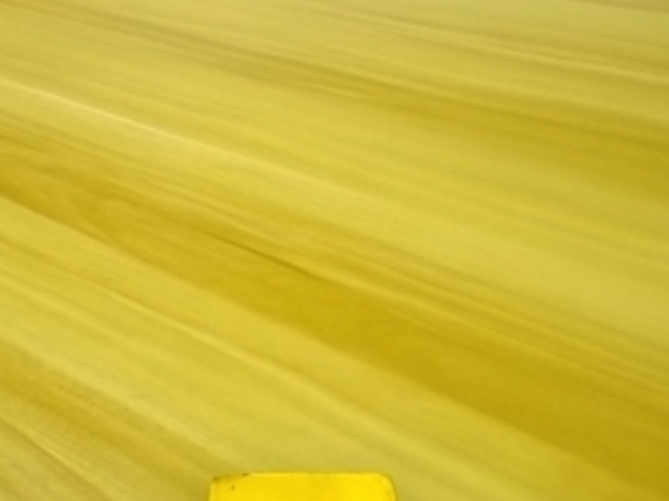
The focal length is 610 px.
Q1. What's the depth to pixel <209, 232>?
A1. 259 millimeters

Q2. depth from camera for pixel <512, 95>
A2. 372 millimeters

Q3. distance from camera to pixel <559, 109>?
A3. 358 millimeters

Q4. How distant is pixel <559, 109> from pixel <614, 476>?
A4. 237 millimeters

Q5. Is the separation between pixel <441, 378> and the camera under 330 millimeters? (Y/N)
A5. Y

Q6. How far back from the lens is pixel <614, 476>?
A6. 178 millimeters

